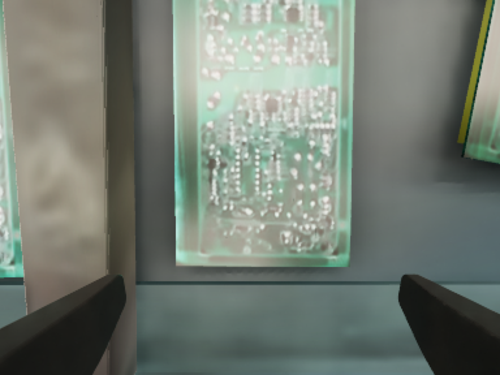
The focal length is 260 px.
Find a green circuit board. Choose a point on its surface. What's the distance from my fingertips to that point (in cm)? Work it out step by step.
Where the fingertips would meet: pixel (262, 289), depth ≈ 8.2 cm
Green circuit board: pixel (240, 132), depth ≈ 12.2 cm
Ahead = object depth - fingertip depth = 12.2 - 8.2 = 4.0 cm
Right of the fingertips ≈ -1.0 cm
Down from the fingertips ≈ -5.8 cm
Distance = √(ahead² + right² + down²) = √(4.0² + (-1.0)² + (-5.8)²) = 7.1 cm
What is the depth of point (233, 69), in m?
0.12
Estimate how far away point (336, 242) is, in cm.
12.4
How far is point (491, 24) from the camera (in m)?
0.12
